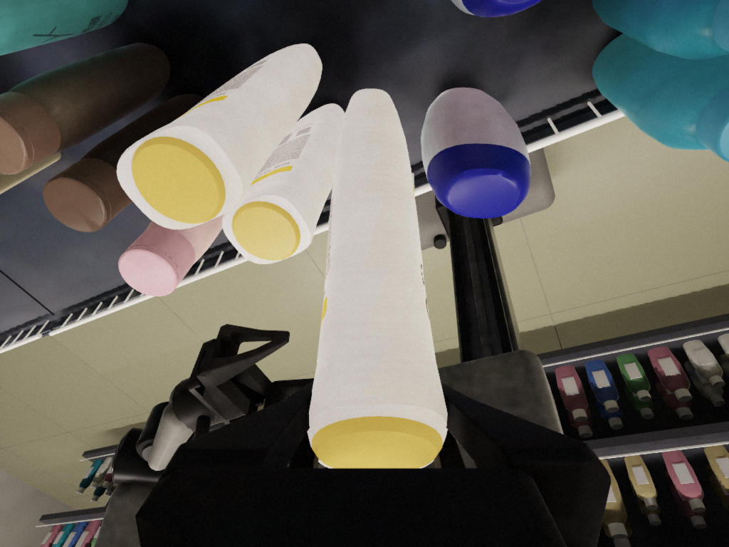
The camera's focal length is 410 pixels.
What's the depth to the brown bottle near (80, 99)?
263 mm
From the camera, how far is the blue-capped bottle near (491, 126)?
263 mm
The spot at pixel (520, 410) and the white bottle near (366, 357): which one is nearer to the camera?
the white bottle near (366, 357)
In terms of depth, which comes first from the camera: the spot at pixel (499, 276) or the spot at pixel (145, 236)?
the spot at pixel (145, 236)
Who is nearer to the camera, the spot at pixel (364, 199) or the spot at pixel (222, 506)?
the spot at pixel (222, 506)
